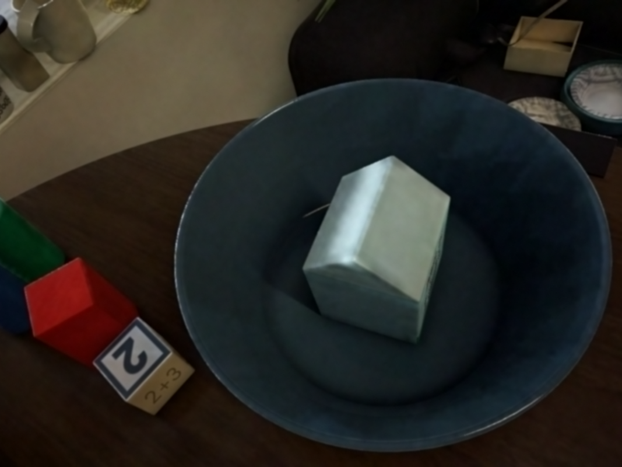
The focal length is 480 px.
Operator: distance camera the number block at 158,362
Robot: 0.224 meters.
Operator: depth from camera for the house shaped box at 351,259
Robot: 0.182 meters.
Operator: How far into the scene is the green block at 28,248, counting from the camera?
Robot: 0.273 meters.
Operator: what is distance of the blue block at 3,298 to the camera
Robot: 0.256 meters.
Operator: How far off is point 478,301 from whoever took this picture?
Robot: 0.243 meters.
